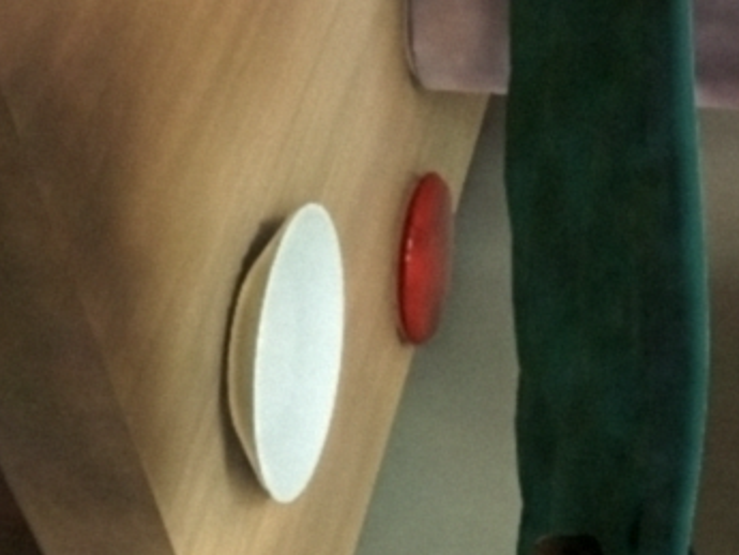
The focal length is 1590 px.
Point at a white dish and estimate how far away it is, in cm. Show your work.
Position in the image: (288, 382)
Opposite edges: (285, 220), (285, 501)
Apparent span = 501 - 220 = 281 px
Real span ≈ 8.9 cm
Depth = focal length · real span / apparent span = 1590 · 8.9 / 281 = 50.4 cm
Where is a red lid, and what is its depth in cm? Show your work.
Position in the image: (418, 245)
Opposite edges: (415, 344), (432, 171)
Apparent span = √((432 - 415)² + (344 - 171)²) = 174 px
Real span ≈ 7.4 cm
Depth = focal length · real span / apparent span = 1590 · 7.4 / 174 = 67.6 cm
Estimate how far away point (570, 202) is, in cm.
18.1
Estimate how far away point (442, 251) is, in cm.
70.3
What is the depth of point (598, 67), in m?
0.162
